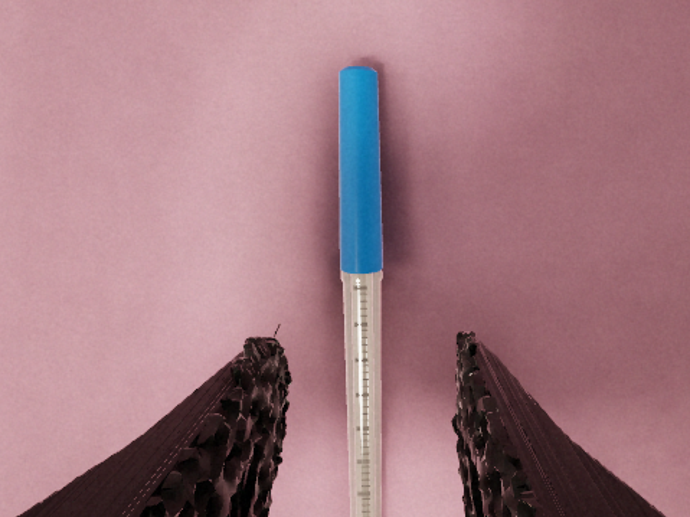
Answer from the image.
Distance from the stick thermometer seen at (362,376) to the surface at (327,79)?
Approximately 0.063 m.
How far is the surface at (644,357) from where the picture was taken?
Estimated at 0.114 m.
What is the depth value of the stick thermometer seen at (362,376)?
About 0.113 m.
At what distance from the camera does the surface at (651,398) appear?
The depth is 0.115 m.
Straight-line distance, the surface at (146,354) to the surface at (644,357)?
Looks like 0.114 m.
The surface at (300,186) is how far from the camera?
Roughly 0.114 m from the viewpoint.
Using depth, how far is the surface at (406,39) from the surface at (300,186)?
That's roughly 0.038 m.
Depth reading at the surface at (65,339)?
That's 0.126 m.
